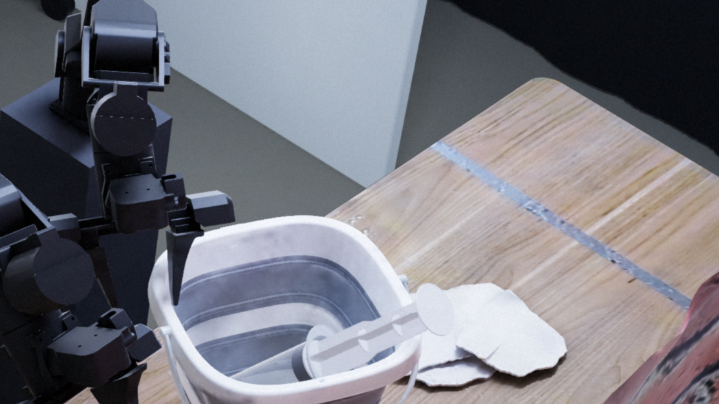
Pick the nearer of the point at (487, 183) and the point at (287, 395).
In this photo, of the point at (487, 183) and the point at (287, 395), the one closer to the camera is the point at (287, 395).

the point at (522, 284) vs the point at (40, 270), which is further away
Comparing how far the point at (522, 284) and the point at (40, 270) are from the camera, the farther is the point at (522, 284).

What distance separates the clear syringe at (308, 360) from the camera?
From the viewpoint of this photo, the clear syringe at (308, 360) is 2.6 m away.

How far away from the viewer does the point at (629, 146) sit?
The camera is separated from the point at (629, 146) by 3.2 m.

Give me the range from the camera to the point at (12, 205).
Looking through the camera, the point at (12, 205) is about 2.3 m away.

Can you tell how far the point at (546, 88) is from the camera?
The scene depth at the point at (546, 88) is 3.3 m.

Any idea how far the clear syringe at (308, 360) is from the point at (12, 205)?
The segment joining the clear syringe at (308, 360) and the point at (12, 205) has a length of 0.4 m.

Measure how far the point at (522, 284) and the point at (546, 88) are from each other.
The point at (522, 284) and the point at (546, 88) are 0.4 m apart.

